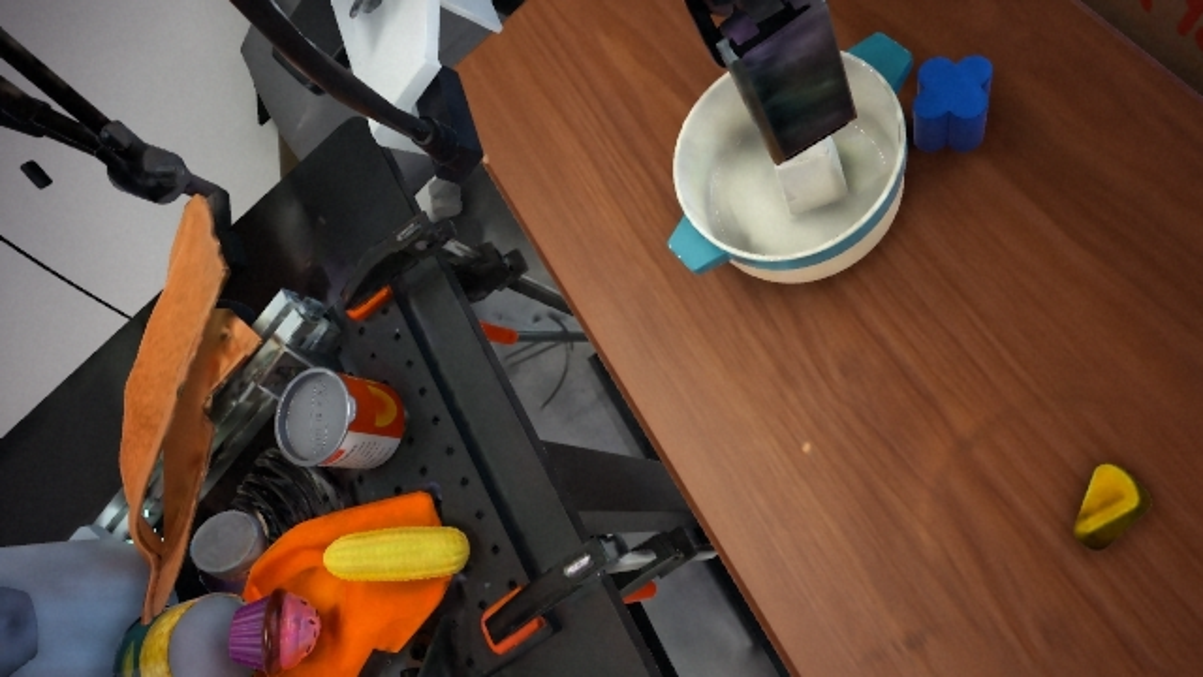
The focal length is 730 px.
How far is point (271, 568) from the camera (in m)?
0.477
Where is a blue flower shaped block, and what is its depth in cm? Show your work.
Position in the image: (948, 102)
Edge pixels: (953, 62), (953, 148)
Span in the image = 148 - 62 = 86 px
Real span ≈ 4.7 cm
Distance = focal length × real span / span in the image = 730 × 4.7 / 86 = 39.9 cm
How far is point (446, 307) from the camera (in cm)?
55.1
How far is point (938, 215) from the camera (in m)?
0.415
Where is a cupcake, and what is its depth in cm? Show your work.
Position in the image: (282, 642)
Edge pixels: (234, 614), (313, 647)
Span in the image = √((313 - 234)² + (647 - 614)²) = 86 px
Real span ≈ 5.1 cm
Distance = focal length × real span / span in the image = 730 × 5.1 / 86 = 43.3 cm
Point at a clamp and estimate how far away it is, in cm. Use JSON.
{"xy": [418, 241], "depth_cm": 52.3}
